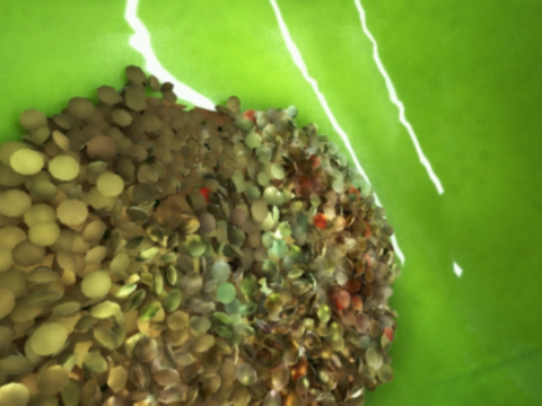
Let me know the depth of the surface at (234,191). 77 mm
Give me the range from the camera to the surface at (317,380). 72 mm
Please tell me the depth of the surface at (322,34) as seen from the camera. 90 mm
